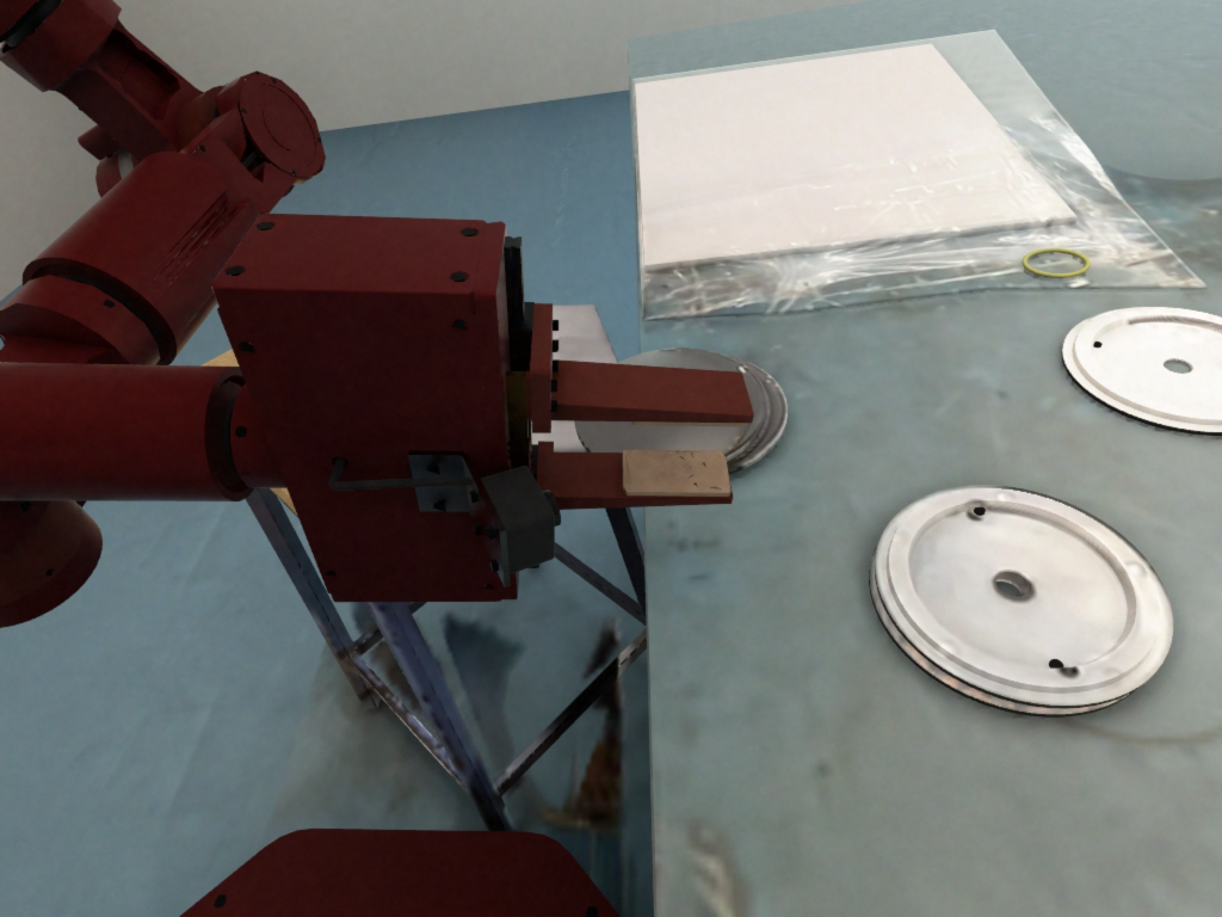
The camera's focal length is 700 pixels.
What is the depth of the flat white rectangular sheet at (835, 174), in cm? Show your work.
True size ~ 31.7 cm
Edge pixels: (637, 187), (1096, 158)
Size in the image = sqrt((1096 - 637)**2 + (187 - 158)**2) = 460 px
Depth = focal length * true size / size in the image = 700 * 31.7 / 460 = 48.2 cm
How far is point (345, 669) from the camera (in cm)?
109.0
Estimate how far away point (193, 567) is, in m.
1.470
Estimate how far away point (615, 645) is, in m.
1.197
